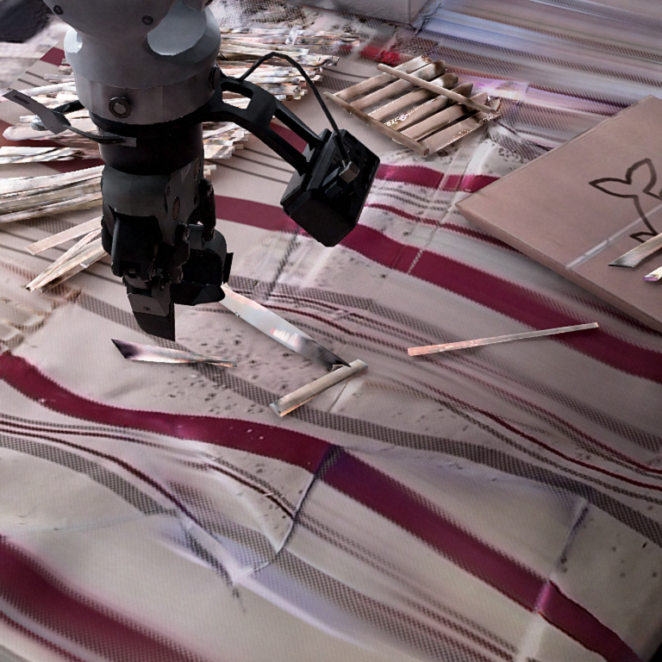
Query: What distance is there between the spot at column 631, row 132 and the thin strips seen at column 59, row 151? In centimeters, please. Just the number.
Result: 39.9
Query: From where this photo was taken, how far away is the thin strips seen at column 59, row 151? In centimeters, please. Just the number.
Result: 118.9
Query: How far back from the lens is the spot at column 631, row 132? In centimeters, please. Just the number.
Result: 118.8
